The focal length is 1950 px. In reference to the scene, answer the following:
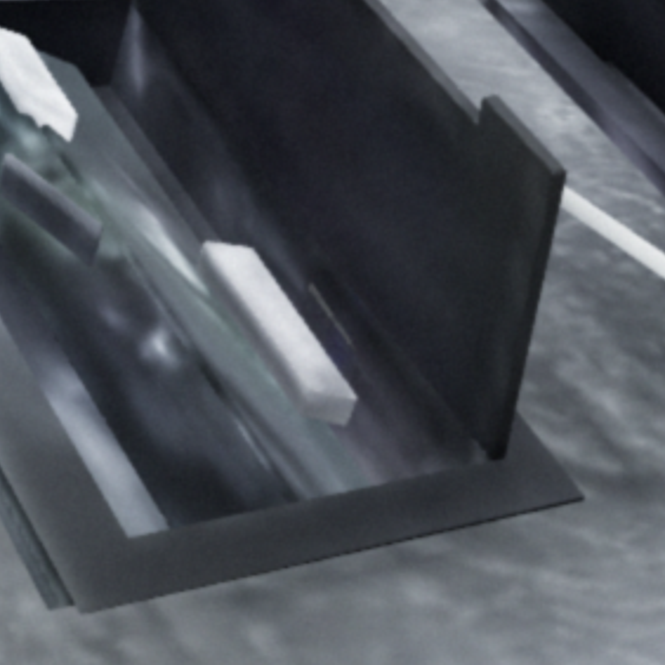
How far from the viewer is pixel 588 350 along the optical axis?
19.65 inches

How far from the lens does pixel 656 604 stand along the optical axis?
1.421 ft

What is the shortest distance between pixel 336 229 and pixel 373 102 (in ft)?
0.163

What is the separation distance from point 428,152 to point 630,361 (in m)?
0.100

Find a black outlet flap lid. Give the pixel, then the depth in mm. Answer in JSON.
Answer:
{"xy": [274, 53], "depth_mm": 488}

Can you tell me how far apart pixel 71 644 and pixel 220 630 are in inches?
1.22

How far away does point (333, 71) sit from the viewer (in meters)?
0.462

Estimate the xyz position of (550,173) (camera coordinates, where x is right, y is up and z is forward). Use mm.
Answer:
(44, 32, 389)

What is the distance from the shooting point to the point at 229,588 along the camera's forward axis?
0.399 m

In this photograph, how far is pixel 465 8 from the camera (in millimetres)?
624

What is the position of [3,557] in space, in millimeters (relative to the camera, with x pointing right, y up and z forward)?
(-65, -45, 388)

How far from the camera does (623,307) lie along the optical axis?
0.519m

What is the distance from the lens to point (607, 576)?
435mm

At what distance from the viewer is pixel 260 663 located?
38.6 cm
